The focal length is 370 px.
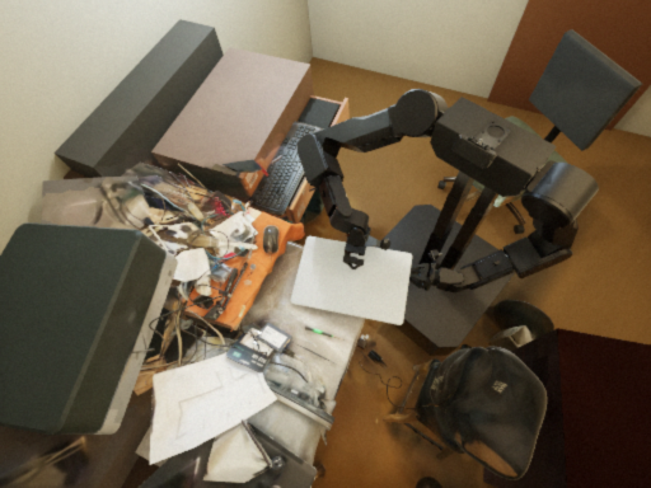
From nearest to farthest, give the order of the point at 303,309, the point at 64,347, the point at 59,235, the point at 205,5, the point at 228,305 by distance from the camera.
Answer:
the point at 64,347
the point at 59,235
the point at 228,305
the point at 303,309
the point at 205,5

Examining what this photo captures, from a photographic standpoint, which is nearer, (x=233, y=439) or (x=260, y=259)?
(x=233, y=439)

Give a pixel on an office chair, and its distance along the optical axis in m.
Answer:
(575, 92), 1.655 m

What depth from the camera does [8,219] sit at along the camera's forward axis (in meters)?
1.236

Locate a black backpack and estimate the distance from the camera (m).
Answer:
(487, 420), 1.043 m

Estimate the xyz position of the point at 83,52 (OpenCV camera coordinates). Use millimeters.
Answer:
(-845, -668, 1280)

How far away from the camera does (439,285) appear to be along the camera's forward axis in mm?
1231

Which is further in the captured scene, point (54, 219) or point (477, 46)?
point (477, 46)

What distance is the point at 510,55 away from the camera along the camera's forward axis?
231.4 centimetres

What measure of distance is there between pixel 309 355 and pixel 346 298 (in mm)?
220

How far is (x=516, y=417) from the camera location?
105.0cm

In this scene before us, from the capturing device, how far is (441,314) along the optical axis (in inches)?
68.37

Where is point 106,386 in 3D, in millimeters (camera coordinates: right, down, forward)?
(-500, 326, 837)

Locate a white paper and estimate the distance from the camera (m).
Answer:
(179,394), 1.003 m

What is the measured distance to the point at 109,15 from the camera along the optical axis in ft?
4.343

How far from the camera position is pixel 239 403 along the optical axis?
3.409 feet

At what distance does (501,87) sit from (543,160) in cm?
202.0

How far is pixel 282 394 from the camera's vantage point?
3.531 feet

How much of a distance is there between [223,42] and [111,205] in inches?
45.83

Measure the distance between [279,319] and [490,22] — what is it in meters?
2.212
